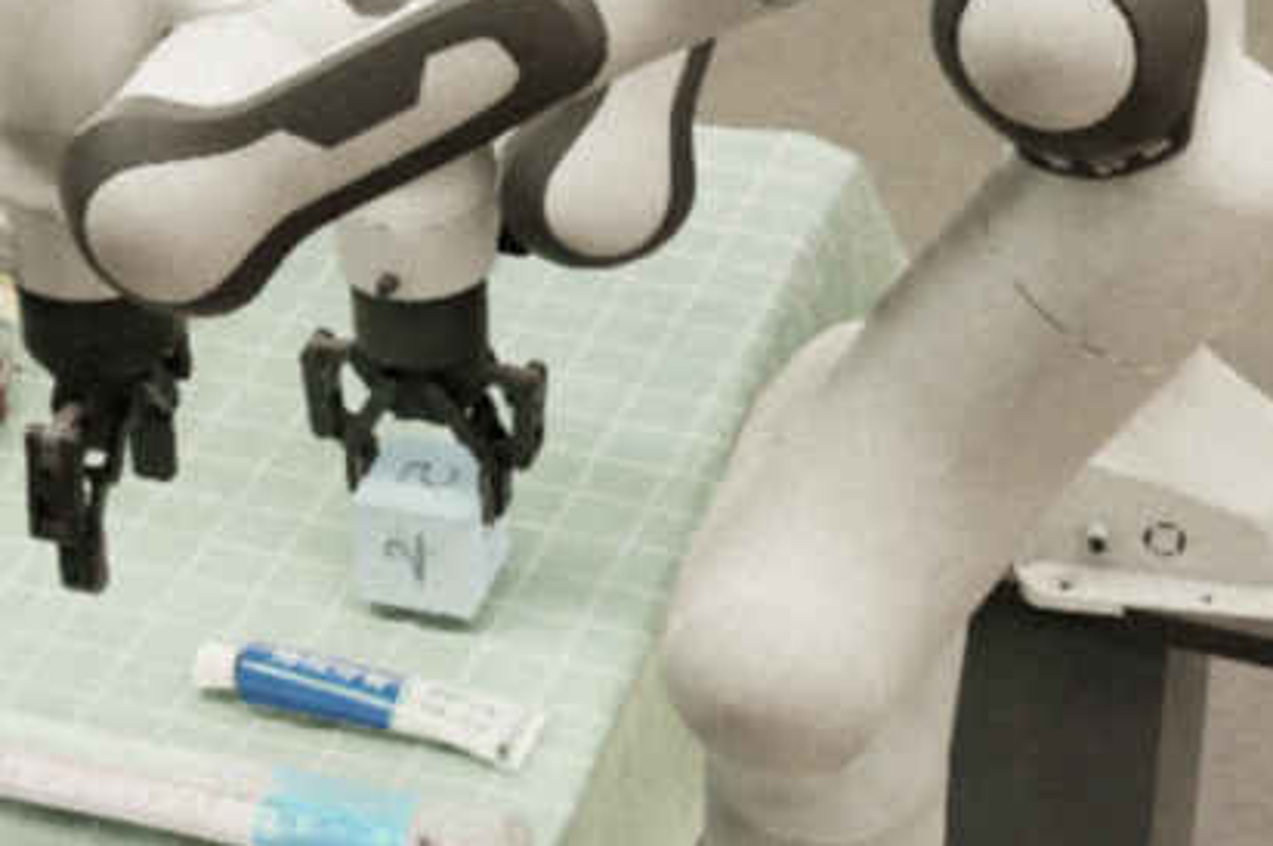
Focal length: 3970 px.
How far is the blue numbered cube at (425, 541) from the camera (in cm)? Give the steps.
Physical size: about 9.6 cm
Edges: (414, 607), (444, 441)
Size in the image = sqrt((444 - 414)^2 + (607 - 441)^2) = 169 px
Depth = focal length * physical size / size in the image = 3970 * 9.6 / 169 = 225.5 cm
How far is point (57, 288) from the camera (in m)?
1.781
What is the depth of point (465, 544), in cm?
221.0
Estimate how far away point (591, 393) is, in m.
2.443
